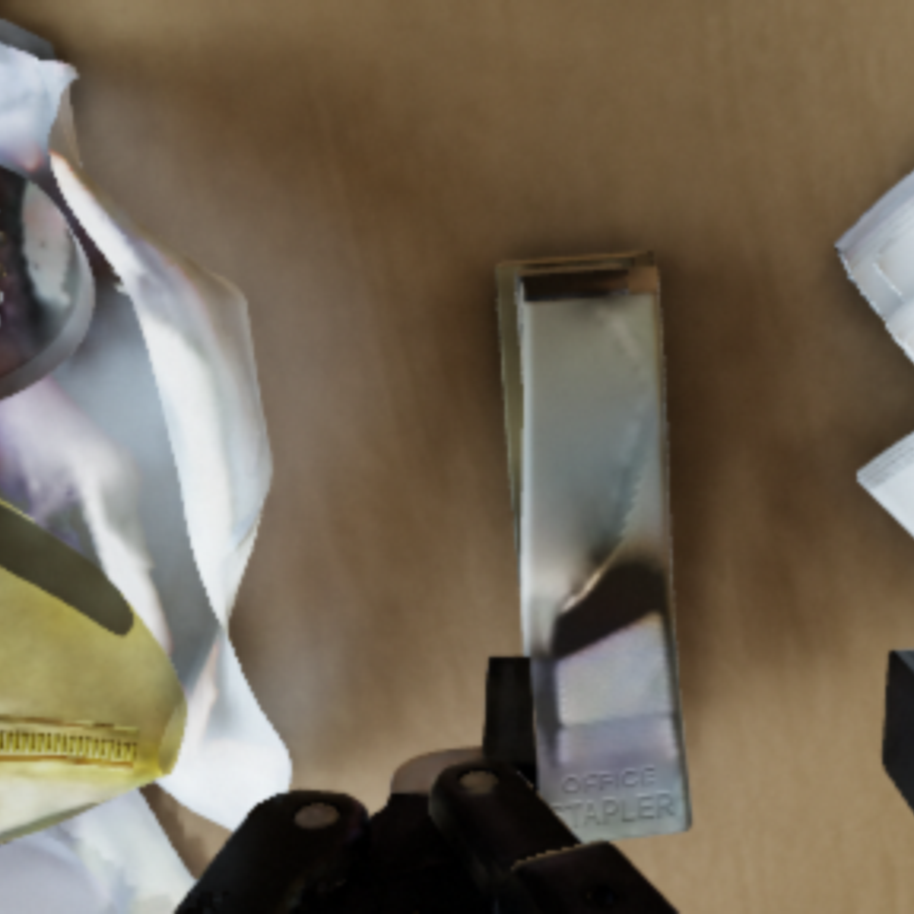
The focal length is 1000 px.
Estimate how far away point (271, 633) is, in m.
0.261
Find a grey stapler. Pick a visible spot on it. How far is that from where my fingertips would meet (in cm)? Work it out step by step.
Where the fingertips would meet: at (701, 696), depth ≈ 16.9 cm
Grey stapler: at (620, 760), depth ≈ 21.7 cm
Ahead = object depth - fingertip depth = 21.7 - 16.9 = 4.8 cm
Right of the fingertips ≈ -1.0 cm
Down from the fingertips ≈ 2.5 cm
Straight-line distance = √(ahead² + right² + down²) = √(4.8² + (-1.0)² + 2.5²) = 5.5 cm
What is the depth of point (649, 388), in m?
0.212
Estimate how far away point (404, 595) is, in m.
0.259
